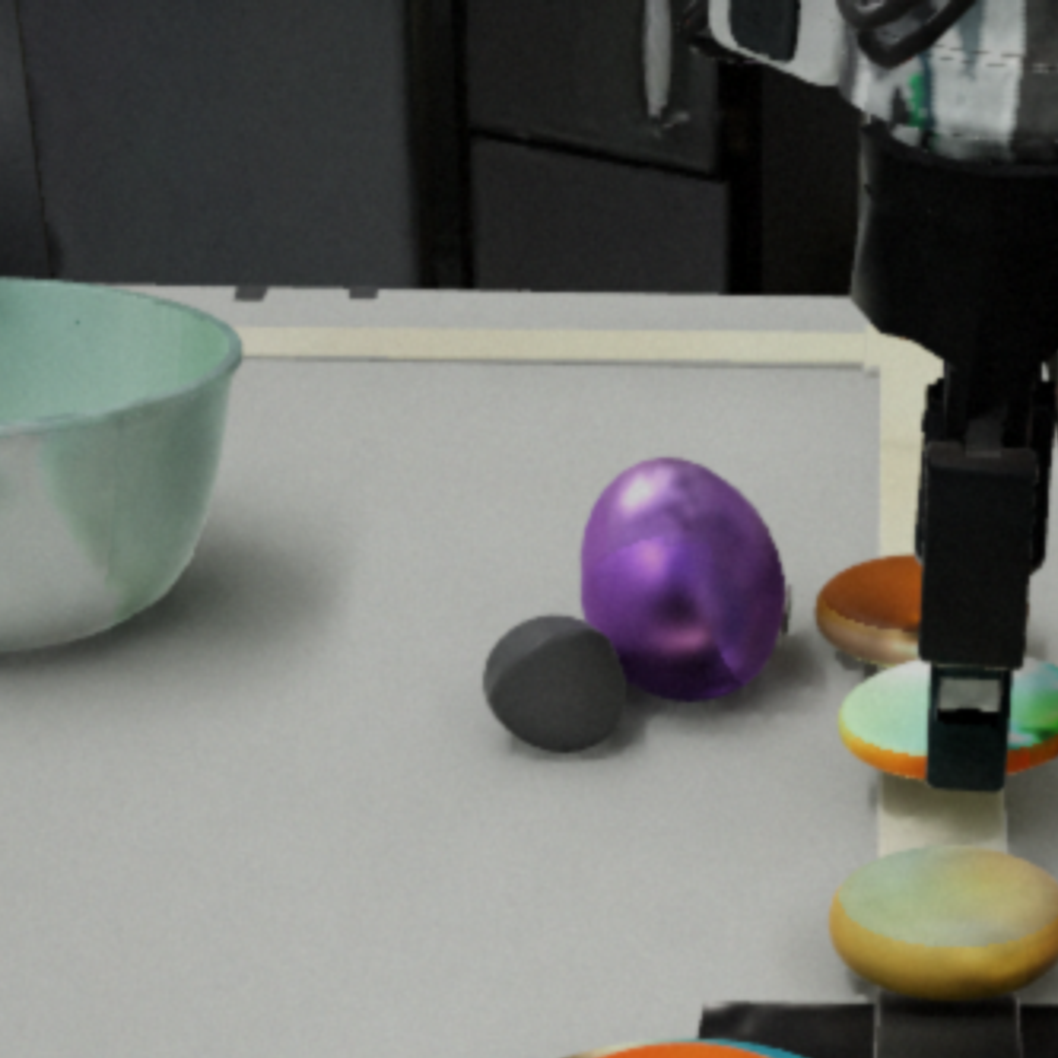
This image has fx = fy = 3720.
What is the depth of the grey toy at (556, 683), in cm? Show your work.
Actual size ≈ 4.0 cm
Edges: (483, 683), (625, 683)
Apparent size = 625 − 483 = 142 px
Depth = focal length × actual size ÷ apparent size = 3720 × 4.0 ÷ 142 = 104.8 cm
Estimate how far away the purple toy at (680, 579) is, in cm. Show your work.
Actual size ≈ 7.0 cm
Edges: (613, 481), (749, 680)
Apparent size = √((749 − 613)² + (680 − 481)²) = 241 px
Depth = focal length × actual size ÷ apparent size = 3720 × 7.0 ÷ 241 = 108.0 cm
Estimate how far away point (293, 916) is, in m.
0.965
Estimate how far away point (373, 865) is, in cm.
99.3
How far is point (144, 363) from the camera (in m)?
1.186
